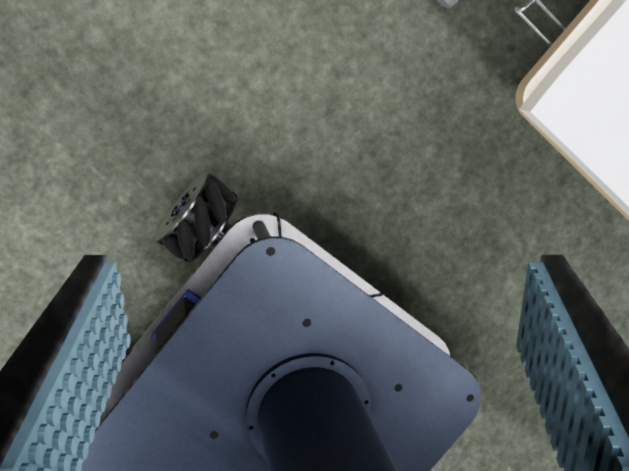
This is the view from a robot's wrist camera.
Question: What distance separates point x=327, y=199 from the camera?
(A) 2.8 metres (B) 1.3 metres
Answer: (B) 1.3 metres

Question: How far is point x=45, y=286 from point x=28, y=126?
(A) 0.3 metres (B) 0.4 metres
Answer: (A) 0.3 metres

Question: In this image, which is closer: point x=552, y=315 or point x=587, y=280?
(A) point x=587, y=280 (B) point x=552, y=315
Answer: (B) point x=552, y=315

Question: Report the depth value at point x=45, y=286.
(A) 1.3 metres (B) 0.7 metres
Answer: (A) 1.3 metres

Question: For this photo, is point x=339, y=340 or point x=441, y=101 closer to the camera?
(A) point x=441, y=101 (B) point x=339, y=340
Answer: (B) point x=339, y=340

